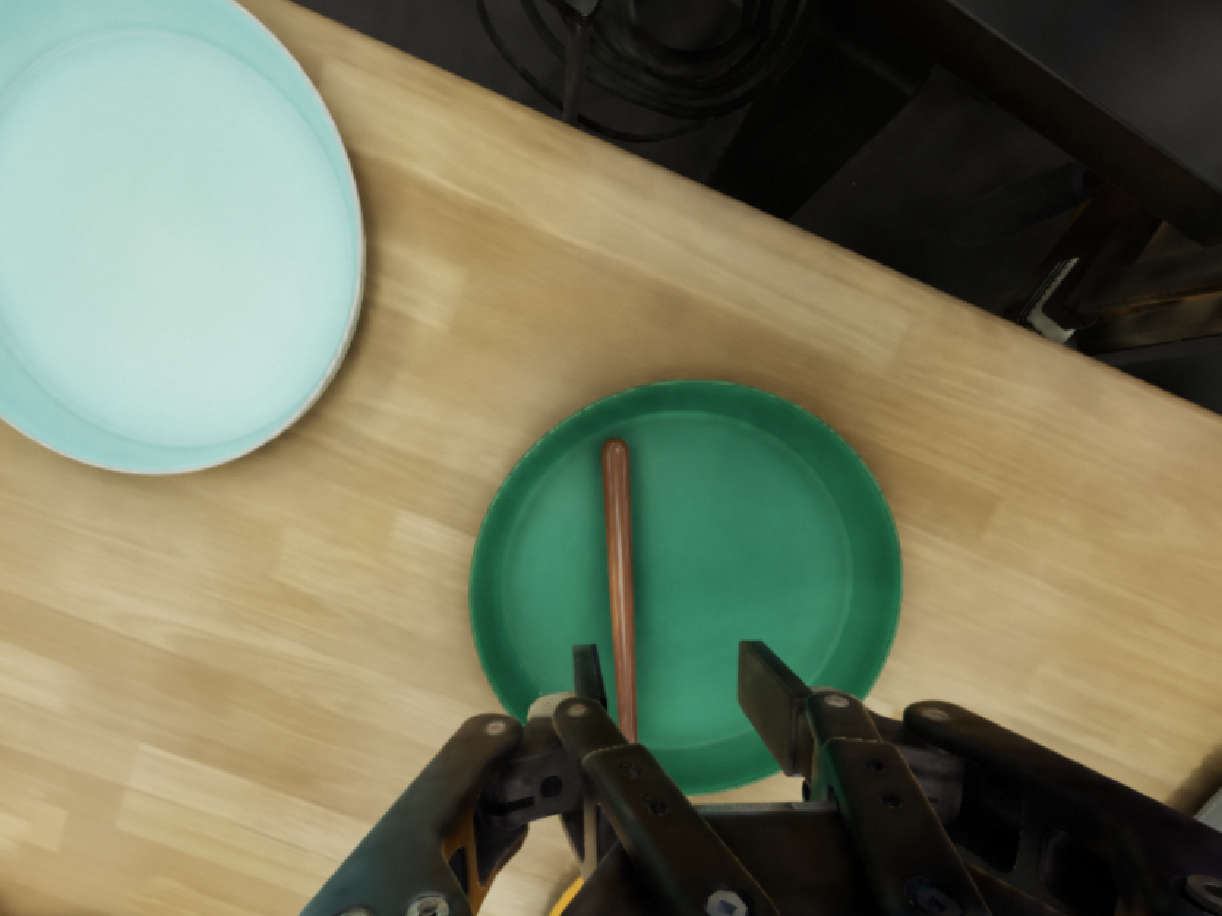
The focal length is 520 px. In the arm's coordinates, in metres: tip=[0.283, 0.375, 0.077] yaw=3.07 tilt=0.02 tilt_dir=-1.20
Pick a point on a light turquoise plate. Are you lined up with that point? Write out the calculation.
Light turquoise plate: pixel (152, 201)
Going straight down, the gripper lands at: (633, 596)
Offset right in the picture ≈ -0.198 m
Offset up in the picture ≈ 0.177 m
Picture right, in the arm's axes = (cos(yaw), sin(yaw)) = (cos(3.07), sin(3.07)) = (-0.997, 0.072)
Picture up, in the arm's axes = (-sin(yaw), cos(yaw)) = (-0.072, -0.997)
Move = offset right · picture right + offset up · picture up = -0.198 · (-0.997, 0.072) + 0.177 · (-0.072, -0.997) = (0.185, -0.191) m
Target = tip + move = (0.283, 0.375) + (0.185, -0.191) = (0.468, 0.184) m
Distance to move = √(0.185² + (-0.191)²) = 0.266 m
Lined up (within 0.02 m)? 0.266 ≥ 0.02, so no
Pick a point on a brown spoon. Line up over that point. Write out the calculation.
Brown spoon: pixel (616, 467)
Going straight down, the gripper lands at: (633, 596)
Offset right in the picture ≈ -0.008 m
Offset up in the picture ≈ 0.061 m
Picture right, in the arm's axes = (cos(yaw), sin(yaw)) = (cos(3.07), sin(3.07)) = (-0.997, 0.072)
Picture up, in the arm's axes = (-sin(yaw), cos(yaw)) = (-0.072, -0.997)
Move = offset right · picture right + offset up · picture up = -0.008 · (-0.997, 0.072) + 0.061 · (-0.072, -0.997) = (0.004, -0.061) m
Target = tip + move = (0.283, 0.375) + (0.004, -0.061) = (0.287, 0.314) m
Distance to move = √(0.004² + (-0.061)²) = 0.061 m
Lined up already (within 0.02 m)? 0.061 ≥ 0.02, so no
